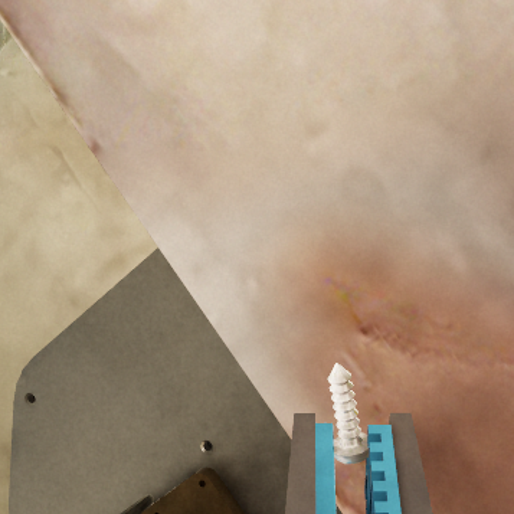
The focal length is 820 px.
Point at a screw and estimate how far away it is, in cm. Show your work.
Position in the image: (353, 445)
Edges: (344, 368), (352, 463)
Span in pixels = √((352 − 344)² + (463 − 368)²) = 95 px
True span ≈ 1.6 cm
Depth = focal length × true span ÷ span in pixels = 820 × 1.6 ÷ 95 = 13.8 cm
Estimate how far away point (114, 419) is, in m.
0.77
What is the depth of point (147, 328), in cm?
74.9
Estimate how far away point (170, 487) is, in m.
0.76
